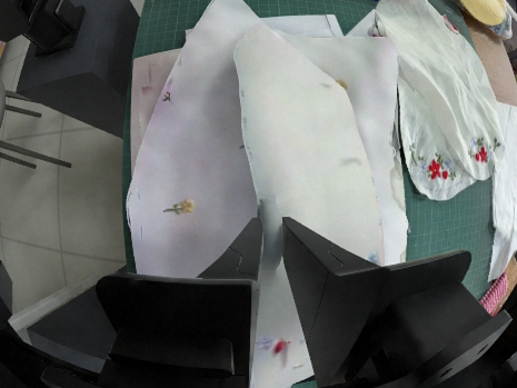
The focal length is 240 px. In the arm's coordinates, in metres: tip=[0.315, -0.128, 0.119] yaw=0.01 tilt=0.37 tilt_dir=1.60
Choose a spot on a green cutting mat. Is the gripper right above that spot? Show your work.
Green cutting mat: at (186, 8)
Spot straight below the gripper: (258, 212)
Offset right in the picture ≈ -0.067 m
Offset up in the picture ≈ 0.199 m
Picture right, in the arm's axes = (cos(yaw), sin(yaw)) = (cos(0.01), sin(0.01)) = (1.000, 0.010)
Picture up, in the arm's axes = (-sin(yaw), cos(yaw)) = (-0.010, 1.000)
Move = offset right · picture right + offset up · picture up = -0.067 · (1.000, 0.010) + 0.199 · (-0.010, 1.000) = (-0.069, 0.198) m
Goal = tip + move = (0.315, -0.128) + (-0.069, 0.198) = (0.246, 0.070) m
Length of the move = √((-0.069)² + 0.198²) = 0.210 m
Lined up (within 0.02 m)? 0.210 ≥ 0.02, so no
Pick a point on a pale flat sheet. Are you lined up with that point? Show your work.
Pale flat sheet: at (143, 73)
Spot straight below the gripper: (258, 212)
Offset right in the picture ≈ -0.099 m
Offset up in the picture ≈ 0.120 m
Picture right, in the arm's axes = (cos(yaw), sin(yaw)) = (cos(0.01), sin(0.01)) = (1.000, 0.010)
Picture up, in the arm's axes = (-sin(yaw), cos(yaw)) = (-0.010, 1.000)
Move = offset right · picture right + offset up · picture up = -0.099 · (1.000, 0.010) + 0.120 · (-0.010, 1.000) = (-0.100, 0.119) m
Goal = tip + move = (0.315, -0.128) + (-0.100, 0.119) = (0.215, -0.009) m
Length of the move = √((-0.100)² + 0.119²) = 0.155 m
Lined up (within 0.02 m)? 0.155 ≥ 0.02, so no
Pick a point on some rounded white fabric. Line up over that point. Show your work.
Rounded white fabric: at (468, 152)
Spot straight below the gripper: (258, 212)
Offset right in the picture ≈ 0.247 m
Offset up in the picture ≈ 0.053 m
Picture right, in the arm's axes = (cos(yaw), sin(yaw)) = (cos(0.01), sin(0.01)) = (1.000, 0.010)
Picture up, in the arm's axes = (-sin(yaw), cos(yaw)) = (-0.010, 1.000)
Move = offset right · picture right + offset up · picture up = 0.247 · (1.000, 0.010) + 0.053 · (-0.010, 1.000) = (0.246, 0.055) m
Goal = tip + move = (0.315, -0.128) + (0.246, 0.055) = (0.561, -0.073) m
Length of the move = √(0.246² + 0.055²) = 0.252 m
Lined up to begin with (within 0.02 m)? 0.252 ≥ 0.02, so no
